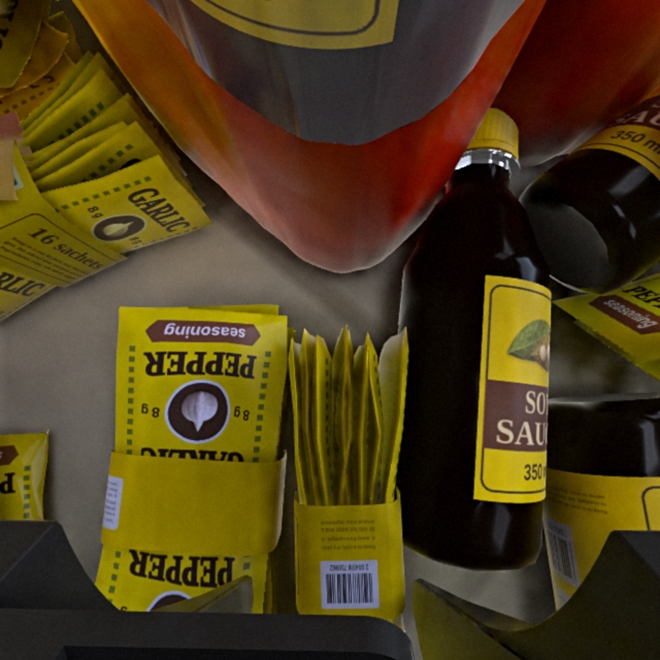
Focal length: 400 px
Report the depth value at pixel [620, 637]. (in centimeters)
Its depth is about 4.5 centimeters.
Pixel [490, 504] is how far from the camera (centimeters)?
That's 13.0 centimeters.
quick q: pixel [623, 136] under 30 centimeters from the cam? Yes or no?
Yes.
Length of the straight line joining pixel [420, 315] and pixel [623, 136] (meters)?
I get 0.104 meters.
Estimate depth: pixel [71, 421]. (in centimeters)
Pixel [71, 421] sits about 19.4 centimeters away.
